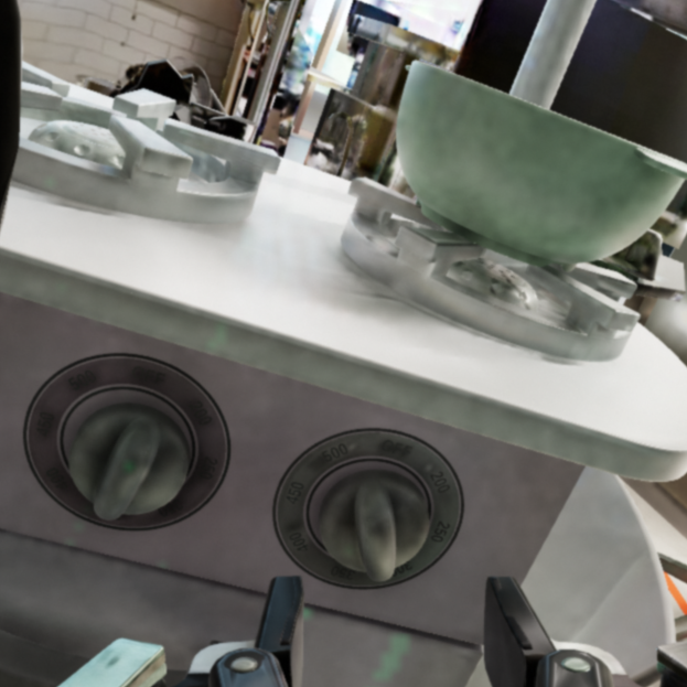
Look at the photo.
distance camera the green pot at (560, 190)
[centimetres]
From the viewpoint of this photo, the green pot at (560, 190) is 26.4 centimetres away.

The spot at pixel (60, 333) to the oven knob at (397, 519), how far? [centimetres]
Taking depth into account, the spot at pixel (60, 333) and the oven knob at (397, 519) are 11.0 centimetres apart.

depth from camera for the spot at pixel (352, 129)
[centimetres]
The spot at pixel (352, 129) sits 189.2 centimetres from the camera.

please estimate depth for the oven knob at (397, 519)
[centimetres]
Looking through the camera, the oven knob at (397, 519) is about 22.5 centimetres away.

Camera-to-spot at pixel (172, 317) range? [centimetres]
The spot at pixel (172, 317) lies at roughly 20.2 centimetres from the camera.

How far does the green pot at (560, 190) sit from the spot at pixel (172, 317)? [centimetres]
Taking depth into account, the spot at pixel (172, 317) and the green pot at (560, 190) are 14.4 centimetres apart.

